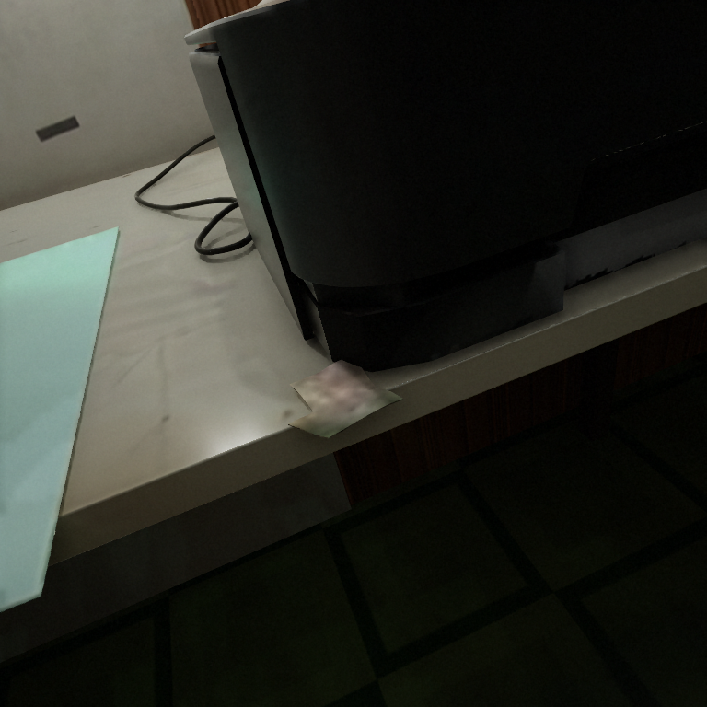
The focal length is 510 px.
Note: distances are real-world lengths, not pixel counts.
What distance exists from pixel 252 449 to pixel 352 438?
0.03 m

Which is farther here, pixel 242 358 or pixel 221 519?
pixel 221 519

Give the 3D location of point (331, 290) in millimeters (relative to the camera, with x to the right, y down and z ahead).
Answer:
(-7, -22, 174)

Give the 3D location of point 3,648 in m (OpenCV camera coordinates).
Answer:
(-0.596, 0.502, 0.866)

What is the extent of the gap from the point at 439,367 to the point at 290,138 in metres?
0.09

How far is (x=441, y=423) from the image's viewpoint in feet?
3.18

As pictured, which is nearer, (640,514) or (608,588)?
(608,588)

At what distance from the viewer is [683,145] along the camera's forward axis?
0.592ft

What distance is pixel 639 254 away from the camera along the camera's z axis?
0.20m

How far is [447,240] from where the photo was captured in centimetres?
15.1

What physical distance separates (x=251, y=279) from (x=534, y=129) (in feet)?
0.54

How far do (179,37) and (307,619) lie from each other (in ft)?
2.73

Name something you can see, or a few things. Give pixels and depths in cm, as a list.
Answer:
- crumpled sheet (351,399): 16.9 cm
- black power cord (178,207): 38.2 cm

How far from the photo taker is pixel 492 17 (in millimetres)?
124

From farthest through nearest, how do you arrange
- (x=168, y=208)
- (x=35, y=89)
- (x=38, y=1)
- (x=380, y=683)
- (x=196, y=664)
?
1. (x=196, y=664)
2. (x=380, y=683)
3. (x=35, y=89)
4. (x=38, y=1)
5. (x=168, y=208)

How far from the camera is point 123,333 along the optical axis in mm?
247

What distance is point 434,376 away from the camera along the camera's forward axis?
0.18 m

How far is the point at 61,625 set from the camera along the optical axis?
2.901 ft
